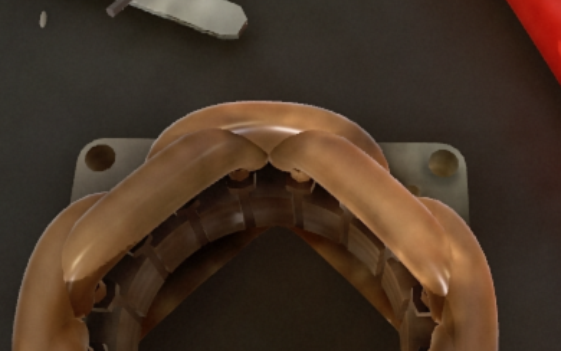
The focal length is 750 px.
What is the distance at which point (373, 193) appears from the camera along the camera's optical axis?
0.105 meters

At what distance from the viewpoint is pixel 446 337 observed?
99 mm

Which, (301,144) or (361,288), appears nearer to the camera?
(301,144)

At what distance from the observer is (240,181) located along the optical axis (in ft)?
0.397

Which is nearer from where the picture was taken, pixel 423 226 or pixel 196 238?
pixel 423 226

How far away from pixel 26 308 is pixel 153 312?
0.037m

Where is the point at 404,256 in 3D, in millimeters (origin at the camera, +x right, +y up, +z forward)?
(18, -11, 105)

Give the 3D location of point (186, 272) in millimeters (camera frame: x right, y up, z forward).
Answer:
(-17, -18, 138)

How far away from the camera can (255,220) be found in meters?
0.131

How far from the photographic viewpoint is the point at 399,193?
0.105m

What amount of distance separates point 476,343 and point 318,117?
3.9 centimetres

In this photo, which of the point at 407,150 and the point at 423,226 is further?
the point at 407,150

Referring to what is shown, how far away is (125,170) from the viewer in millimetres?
126

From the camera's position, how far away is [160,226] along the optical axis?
12.1 cm

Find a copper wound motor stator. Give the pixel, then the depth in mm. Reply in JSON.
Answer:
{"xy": [148, 196], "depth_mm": 107}

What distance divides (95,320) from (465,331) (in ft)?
0.182

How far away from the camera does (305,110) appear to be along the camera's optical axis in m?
0.112
